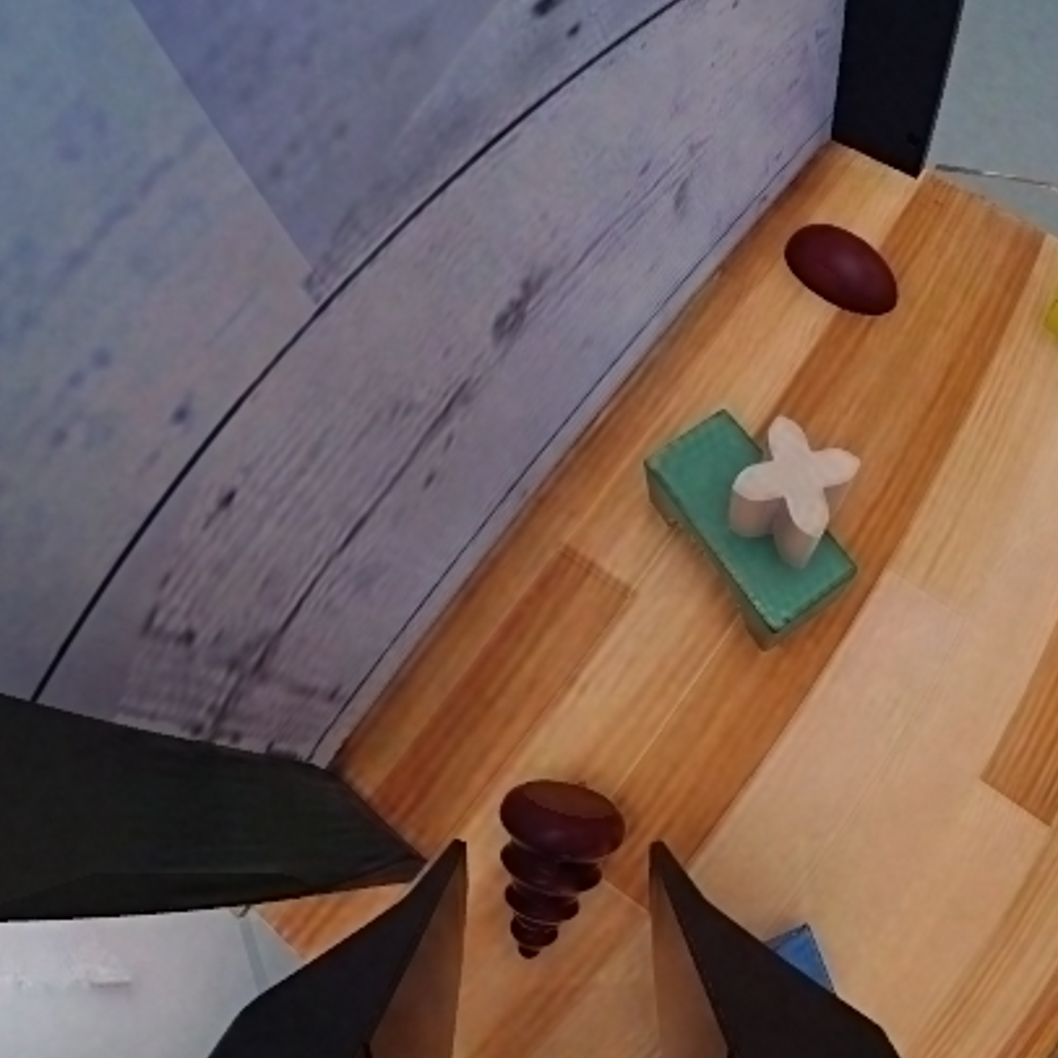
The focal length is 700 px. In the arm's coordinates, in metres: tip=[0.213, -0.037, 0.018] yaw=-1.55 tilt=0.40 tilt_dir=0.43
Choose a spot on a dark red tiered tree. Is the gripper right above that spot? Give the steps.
Dark red tiered tree: at (548, 861)
Spot straight below the gripper: (572, 857)
Gap right in the image ≈ -0.006 m
Gap up in the image ≈ -0.001 m
Image right, in the arm's axes = (cos(yaw), sin(yaw)) = (cos(-1.55), sin(-1.55)) = (0.021, -1.000)
Image up, in the arm's axes = (-sin(yaw), cos(yaw)) = (1.000, 0.021)
Move = gap right · image right + gap up · image up = -0.006 · (0.021, -1.000) + (-0.001) · (1.000, 0.021) = (-0.001, 0.006) m
New position = tip + move = (0.213, -0.037) + (-0.001, 0.006) = (0.212, -0.031) m
Length of the move = √((-0.001)² + 0.006²) = 0.006 m
Lined up (within 0.02 m)? 0.006 < 0.02, so yes
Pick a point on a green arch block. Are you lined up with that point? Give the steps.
Green arch block: at (720, 444)
Spot straight below the gripper: (572, 857)
Gap right in the image ≈ 0.041 m
Gap up in the image ≈ 0.110 m
Image right, in the arm's axes = (cos(yaw), sin(yaw)) = (cos(-1.55), sin(-1.55)) = (0.021, -1.000)
Image up, in the arm's axes = (-sin(yaw), cos(yaw)) = (1.000, 0.021)
Move = gap right · image right + gap up · image up = 0.041 · (0.021, -1.000) + 0.110 · (1.000, 0.021) = (0.111, -0.039) m
New position = tip + move = (0.213, -0.037) + (0.111, -0.039) = (0.324, -0.076) m
Length of the move = √(0.111² + (-0.039)²) = 0.118 m
Lined up (within 0.02 m)? 0.118 ≥ 0.02, so no
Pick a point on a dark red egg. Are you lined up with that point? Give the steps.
Dark red egg: at (863, 282)
Spot straight below the gripper: (572, 857)
Gap right in the image ≈ 0.102 m
Gap up in the image ≈ 0.184 m
Image right, in the arm's axes = (cos(yaw), sin(yaw)) = (cos(-1.55), sin(-1.55)) = (0.021, -1.000)
Image up, in the arm's axes = (-sin(yaw), cos(yaw)) = (1.000, 0.021)
Move = gap right · image right + gap up · image up = 0.102 · (0.021, -1.000) + 0.184 · (1.000, 0.021) = (0.186, -0.098) m
New position = tip + move = (0.213, -0.037) + (0.186, -0.098) = (0.399, -0.135) m
Length of the move = √(0.186² + (-0.098)²) = 0.210 m
Lined up (within 0.02 m)? 0.210 ≥ 0.02, so no
